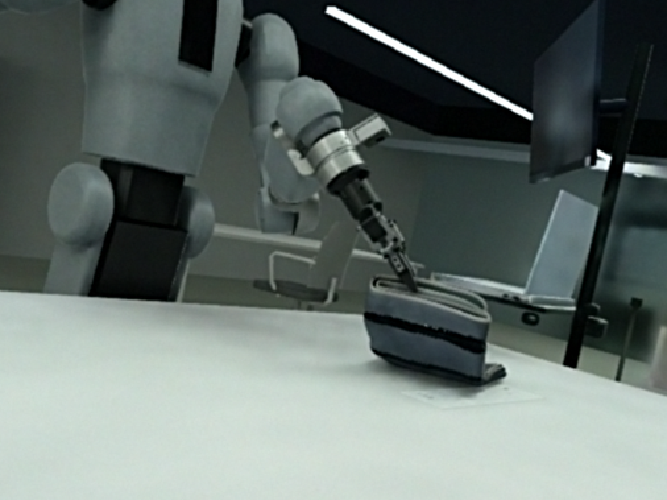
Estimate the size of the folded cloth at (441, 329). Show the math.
True span ≈ 17.7 cm
Edge pixels: (365, 311), (486, 341)
Span in the image = √((486 − 365)² + (341 − 311)²) = 125 px
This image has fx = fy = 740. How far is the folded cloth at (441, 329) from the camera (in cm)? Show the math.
Distance from the camera = focal length × true span ÷ span in the image = 740 × 17.7 ÷ 125 = 104.8 cm
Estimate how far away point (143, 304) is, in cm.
127.0
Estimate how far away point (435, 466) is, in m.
0.69
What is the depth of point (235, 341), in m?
1.11
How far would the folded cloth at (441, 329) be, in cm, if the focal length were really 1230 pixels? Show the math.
Distance from the camera = focal length × true span ÷ span in the image = 1230 × 17.7 ÷ 125 = 174.2 cm
